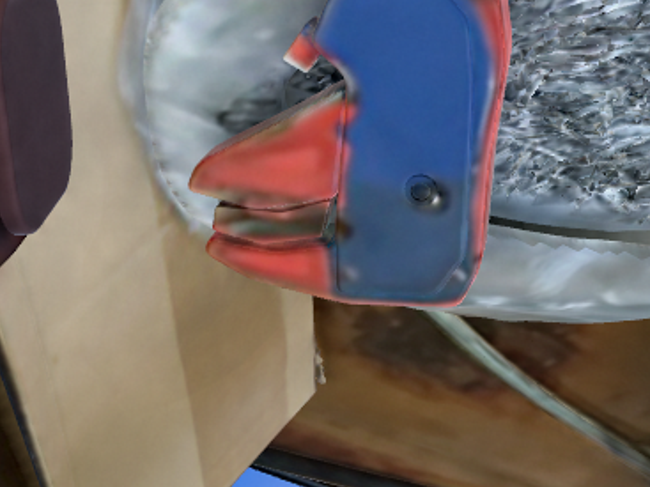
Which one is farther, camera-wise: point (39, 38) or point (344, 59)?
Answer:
point (344, 59)
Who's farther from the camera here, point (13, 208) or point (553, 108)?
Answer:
point (553, 108)
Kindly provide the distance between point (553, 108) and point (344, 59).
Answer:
7.4 cm
